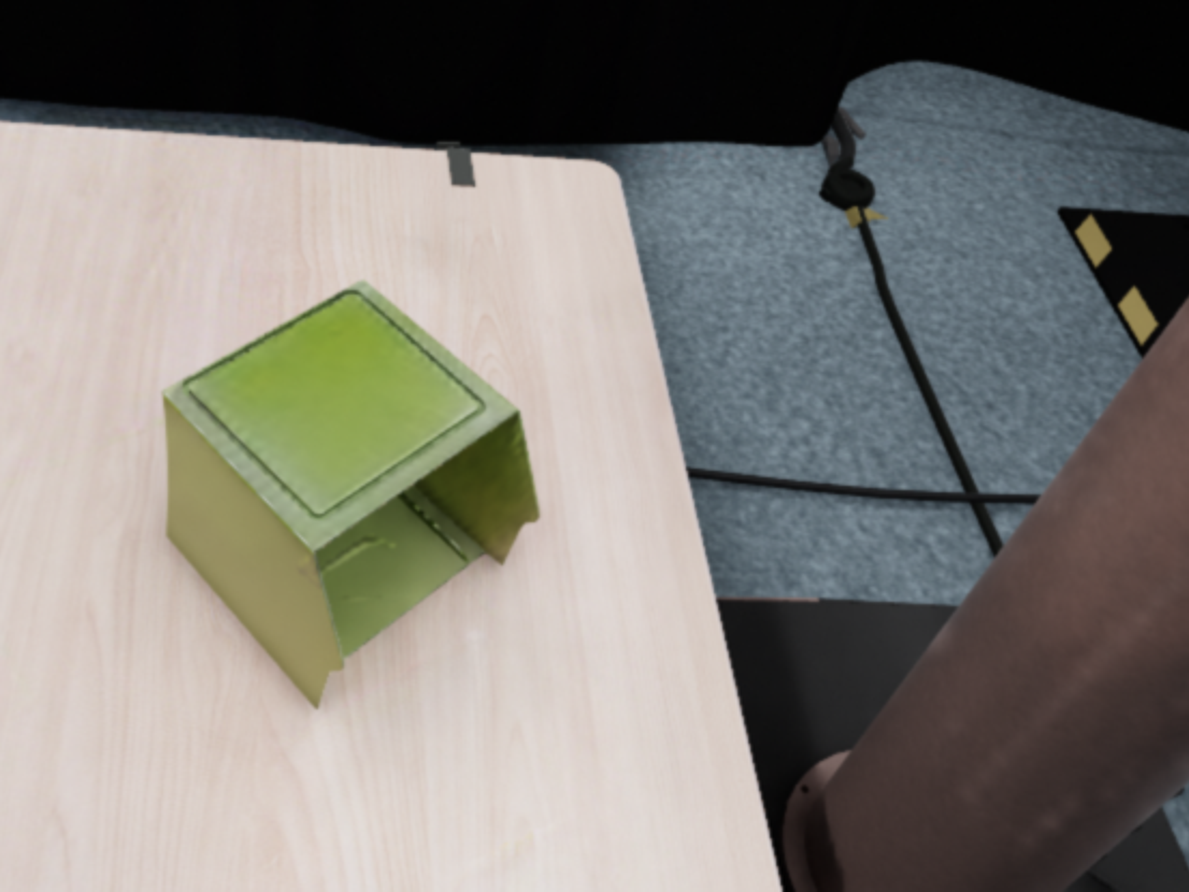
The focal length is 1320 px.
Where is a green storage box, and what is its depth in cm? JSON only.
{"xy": [368, 461], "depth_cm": 65.0}
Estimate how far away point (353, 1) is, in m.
1.879
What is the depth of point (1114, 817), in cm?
78.4
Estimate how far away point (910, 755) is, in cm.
87.2
